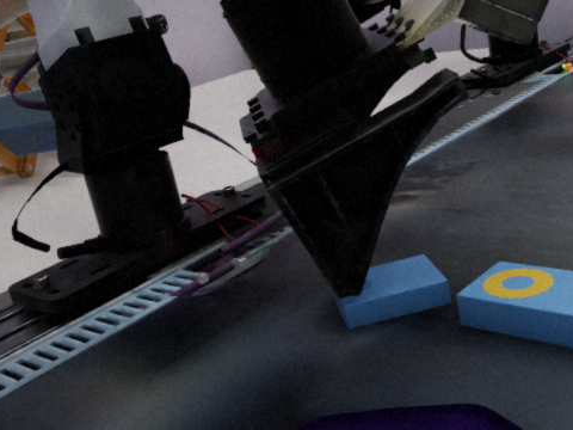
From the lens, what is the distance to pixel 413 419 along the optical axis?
28.6 centimetres

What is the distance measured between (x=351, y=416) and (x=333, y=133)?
12.2 centimetres

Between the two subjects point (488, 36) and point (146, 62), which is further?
point (488, 36)

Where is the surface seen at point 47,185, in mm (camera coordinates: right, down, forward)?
(-290, -35, 910)

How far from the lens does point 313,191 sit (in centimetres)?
35.9

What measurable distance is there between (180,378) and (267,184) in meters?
0.111

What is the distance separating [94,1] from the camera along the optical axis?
1.595ft

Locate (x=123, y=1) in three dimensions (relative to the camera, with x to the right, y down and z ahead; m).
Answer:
(-0.108, -0.141, 0.498)

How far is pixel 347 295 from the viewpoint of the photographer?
0.380 metres

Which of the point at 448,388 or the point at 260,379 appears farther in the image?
the point at 260,379

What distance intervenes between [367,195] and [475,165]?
0.281 m

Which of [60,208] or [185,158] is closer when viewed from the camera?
[60,208]

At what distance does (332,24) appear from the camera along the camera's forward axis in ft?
1.157

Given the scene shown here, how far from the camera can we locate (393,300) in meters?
0.384

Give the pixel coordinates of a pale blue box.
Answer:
(418,290)

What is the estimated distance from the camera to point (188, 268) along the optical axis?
527 mm

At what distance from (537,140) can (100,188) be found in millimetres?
373

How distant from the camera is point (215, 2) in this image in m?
1.633
